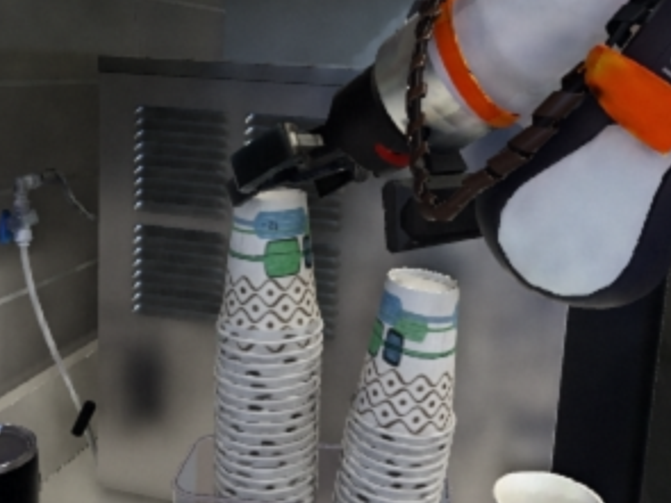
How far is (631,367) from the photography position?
2.216ft

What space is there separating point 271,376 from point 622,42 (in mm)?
380

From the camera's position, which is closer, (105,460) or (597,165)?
(597,165)

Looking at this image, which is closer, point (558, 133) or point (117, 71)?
point (558, 133)

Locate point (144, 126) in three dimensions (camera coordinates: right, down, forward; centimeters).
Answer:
(-18.2, -12.0, 73.9)

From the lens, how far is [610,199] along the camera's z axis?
34.9cm

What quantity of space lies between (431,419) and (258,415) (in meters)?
0.135

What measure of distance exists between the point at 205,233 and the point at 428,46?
363mm

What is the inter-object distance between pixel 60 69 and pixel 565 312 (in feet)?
1.815

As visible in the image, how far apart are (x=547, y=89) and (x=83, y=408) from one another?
586mm

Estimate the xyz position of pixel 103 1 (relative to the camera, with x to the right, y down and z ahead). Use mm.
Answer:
(-261, -282, 859)

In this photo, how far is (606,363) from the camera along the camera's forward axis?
680 mm

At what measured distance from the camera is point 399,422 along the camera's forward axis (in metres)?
0.622

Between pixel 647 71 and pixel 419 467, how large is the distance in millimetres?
400

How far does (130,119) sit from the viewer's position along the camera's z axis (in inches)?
29.09

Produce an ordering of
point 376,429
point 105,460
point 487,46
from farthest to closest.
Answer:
point 105,460 → point 376,429 → point 487,46

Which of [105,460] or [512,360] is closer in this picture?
[512,360]

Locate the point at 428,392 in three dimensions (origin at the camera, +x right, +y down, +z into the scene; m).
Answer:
(0.072, 0.108, 0.620)

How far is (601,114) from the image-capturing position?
33.9 centimetres

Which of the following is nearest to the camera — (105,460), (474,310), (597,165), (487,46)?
(597,165)

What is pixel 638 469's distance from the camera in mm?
700

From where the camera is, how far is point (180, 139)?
0.734 meters

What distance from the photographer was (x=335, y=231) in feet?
2.345
